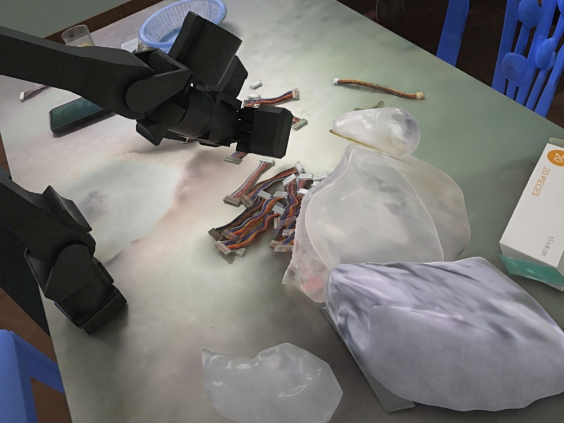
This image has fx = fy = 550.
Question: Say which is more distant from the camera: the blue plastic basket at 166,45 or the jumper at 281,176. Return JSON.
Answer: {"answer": "blue plastic basket"}

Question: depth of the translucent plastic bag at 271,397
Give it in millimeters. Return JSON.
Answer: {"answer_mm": 565}

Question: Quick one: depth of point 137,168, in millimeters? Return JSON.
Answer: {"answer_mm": 900}

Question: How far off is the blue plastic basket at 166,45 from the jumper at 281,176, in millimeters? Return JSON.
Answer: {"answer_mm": 448}

